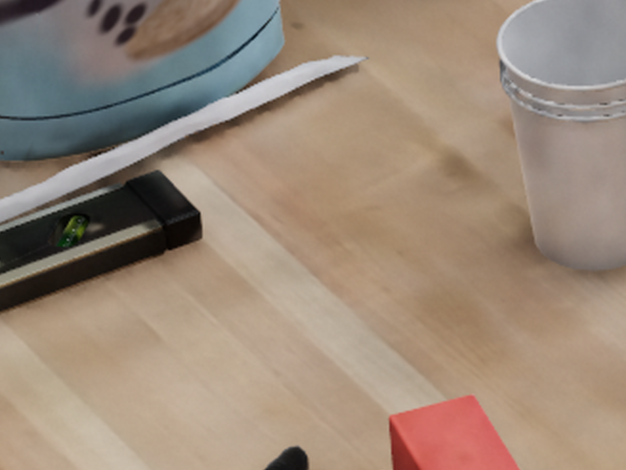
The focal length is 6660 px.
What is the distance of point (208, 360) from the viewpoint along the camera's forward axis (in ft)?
9.668

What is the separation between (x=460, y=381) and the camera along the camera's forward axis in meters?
2.921

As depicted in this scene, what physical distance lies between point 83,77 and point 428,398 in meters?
0.253

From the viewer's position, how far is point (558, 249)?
2981mm

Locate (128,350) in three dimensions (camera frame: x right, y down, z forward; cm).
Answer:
(-8.2, 5.1, 295.7)

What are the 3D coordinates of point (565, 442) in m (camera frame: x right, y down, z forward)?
(0.109, 0.090, 2.879)

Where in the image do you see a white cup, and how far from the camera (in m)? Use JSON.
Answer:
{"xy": [541, 46], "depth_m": 2.980}

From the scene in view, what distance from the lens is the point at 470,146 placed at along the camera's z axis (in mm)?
3070

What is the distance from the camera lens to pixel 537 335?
2.945m

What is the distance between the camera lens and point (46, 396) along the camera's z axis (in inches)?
115.47

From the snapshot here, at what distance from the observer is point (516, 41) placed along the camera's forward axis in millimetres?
2967

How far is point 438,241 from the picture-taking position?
3009mm
